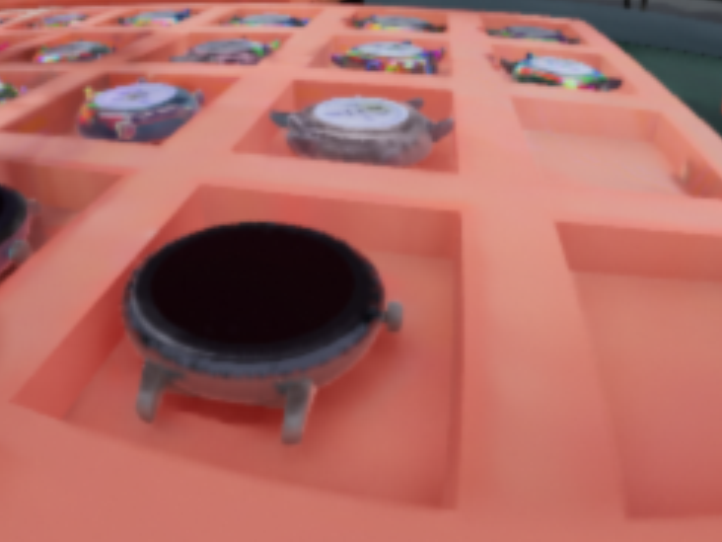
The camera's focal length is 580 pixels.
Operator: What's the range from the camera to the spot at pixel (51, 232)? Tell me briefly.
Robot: From where the picture was taken, the spot at pixel (51, 232) is about 119 millimeters away.
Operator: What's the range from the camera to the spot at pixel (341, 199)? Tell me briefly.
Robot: From where the picture was taken, the spot at pixel (341, 199) is about 116 millimeters away.
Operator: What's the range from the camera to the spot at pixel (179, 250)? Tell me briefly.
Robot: From where the picture was taken, the spot at pixel (179, 250) is about 97 millimeters away.
